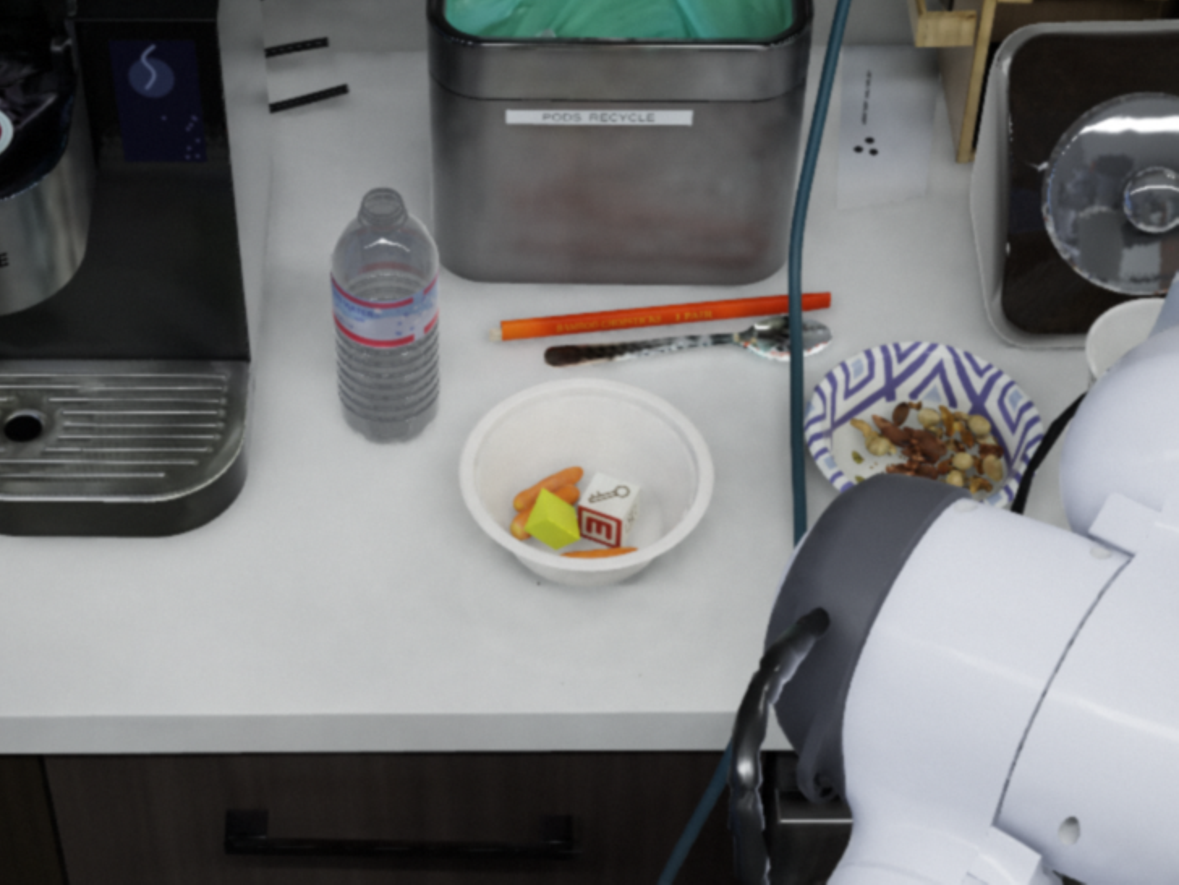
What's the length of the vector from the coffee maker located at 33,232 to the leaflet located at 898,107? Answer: 0.72 m
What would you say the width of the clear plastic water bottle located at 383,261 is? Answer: 0.07 m
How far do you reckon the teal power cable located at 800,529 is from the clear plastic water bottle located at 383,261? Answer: 0.31 m
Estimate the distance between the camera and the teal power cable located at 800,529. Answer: 1.78 m
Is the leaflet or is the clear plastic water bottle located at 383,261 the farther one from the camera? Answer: the leaflet
